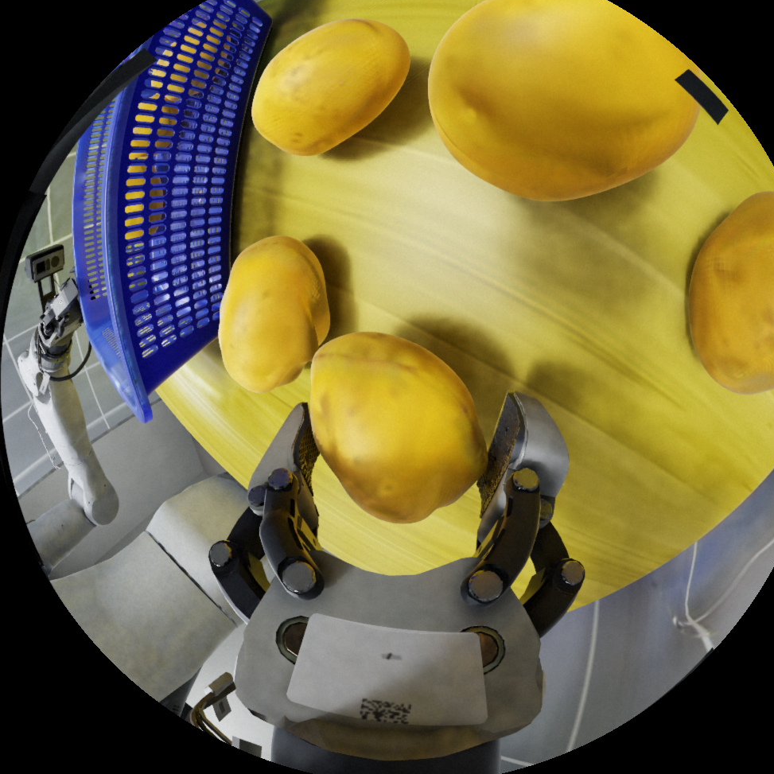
Prompt: From the jaws, how far left or right is the yellow potato seen at (304, 94)?
Response: 1.4 inches to the left.

Prompt: After going 2.6 inches forward, am I still short of the blue plastic basket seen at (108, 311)?
Response: Yes.

Prompt: Before grasping the blue plastic basket, does the gripper need to go left?
Response: Yes.

Prompt: From the tips of the fingers, how far forward along the approach axis is the yellow potato seen at (304, 94)?
Response: About 0.6 inches.

